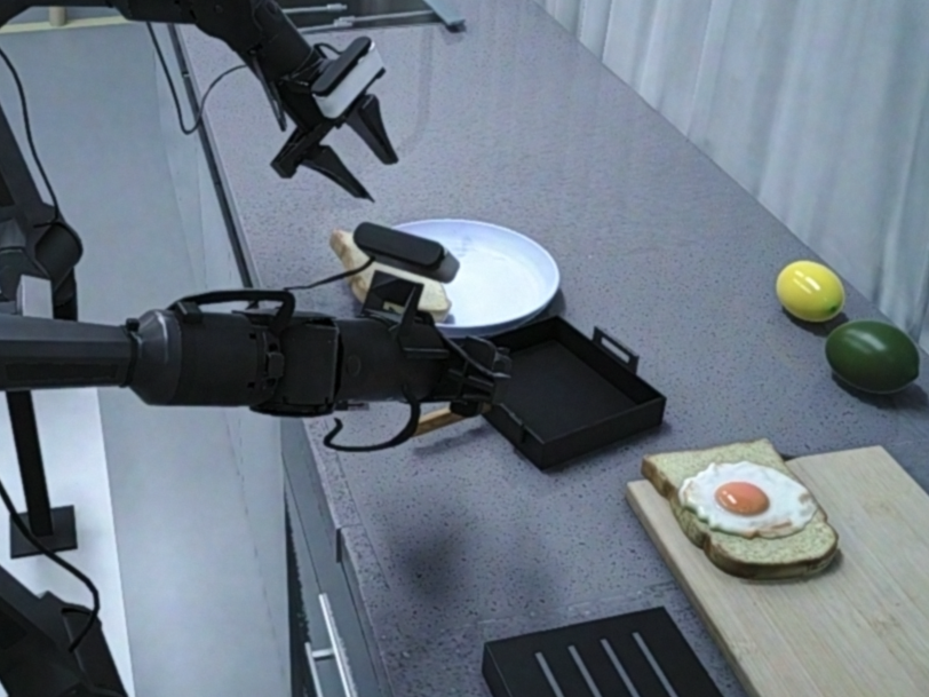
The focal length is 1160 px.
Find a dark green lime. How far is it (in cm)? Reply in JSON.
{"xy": [851, 343], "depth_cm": 105.9}
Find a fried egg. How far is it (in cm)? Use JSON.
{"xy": [727, 506], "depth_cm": 88.7}
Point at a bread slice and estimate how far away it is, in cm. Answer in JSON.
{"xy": [744, 555], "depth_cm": 85.9}
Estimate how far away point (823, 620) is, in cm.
82.8
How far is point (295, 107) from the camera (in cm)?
106.2
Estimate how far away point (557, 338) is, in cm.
114.7
